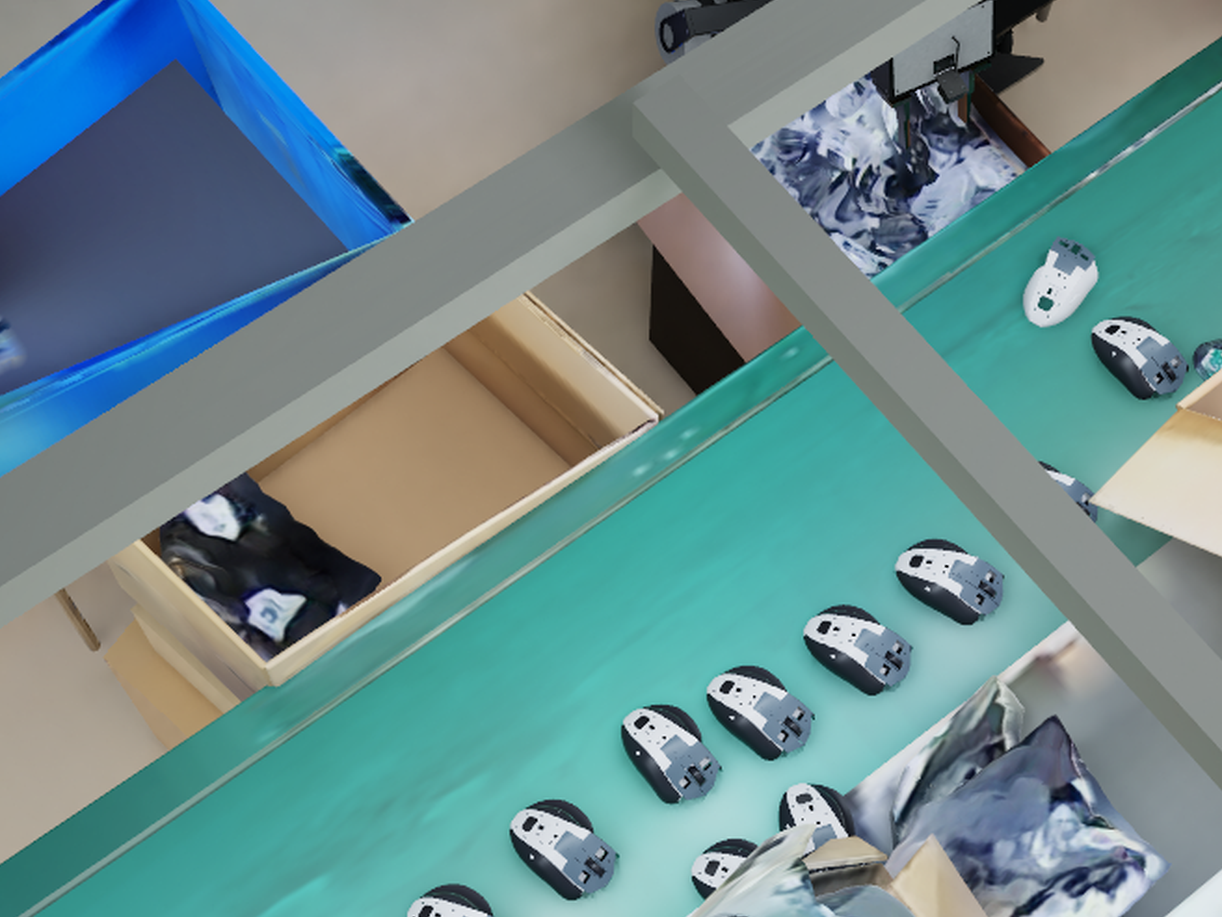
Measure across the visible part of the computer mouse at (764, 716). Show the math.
Real size: about 11.4 cm
Opposite edges: (721, 673), (797, 749)
Size in the image = sqrt((797 - 721)^2 + (749 - 673)^2) = 107 px
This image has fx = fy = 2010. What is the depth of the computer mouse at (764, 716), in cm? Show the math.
Distance from the camera = focal length * real size / size in the image = 2010 * 11.4 / 107 = 214.1 cm
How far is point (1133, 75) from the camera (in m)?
3.38
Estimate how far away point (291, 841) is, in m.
2.05
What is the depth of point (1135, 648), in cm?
91.6
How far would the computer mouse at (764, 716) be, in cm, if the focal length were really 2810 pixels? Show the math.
Distance from the camera = focal length * real size / size in the image = 2810 * 11.4 / 107 = 299.4 cm
